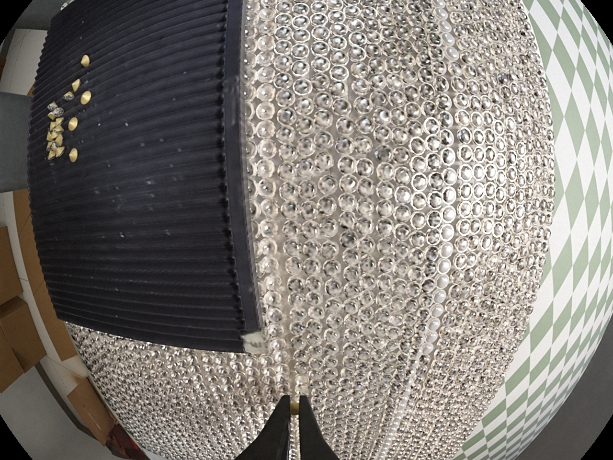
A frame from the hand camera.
The estimated depth of the surface at x=408, y=415 from the camera is 10.9 centimeters.
The camera sees the surface at x=488, y=271 at a depth of 9.0 centimeters.
The range from the camera to the surface at x=241, y=53 is 6.7 centimeters.
